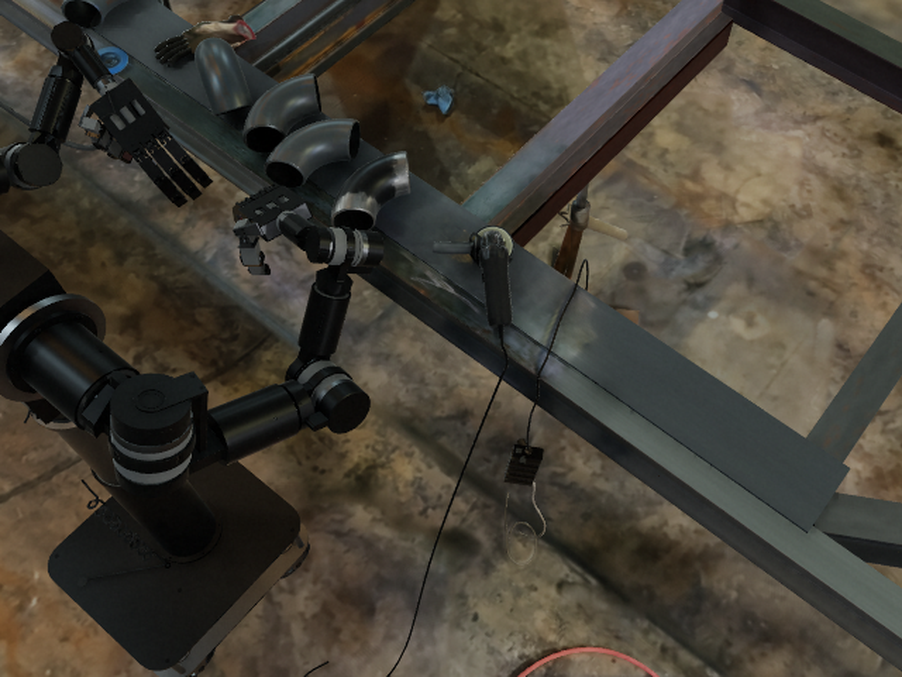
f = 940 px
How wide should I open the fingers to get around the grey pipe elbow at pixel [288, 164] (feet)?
0.4 feet.
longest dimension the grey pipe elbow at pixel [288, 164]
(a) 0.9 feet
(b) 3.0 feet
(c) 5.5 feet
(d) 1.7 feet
(a) 0.9 feet
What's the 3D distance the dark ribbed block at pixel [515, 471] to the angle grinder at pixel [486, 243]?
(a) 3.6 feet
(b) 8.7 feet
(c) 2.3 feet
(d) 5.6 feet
(c) 2.3 feet
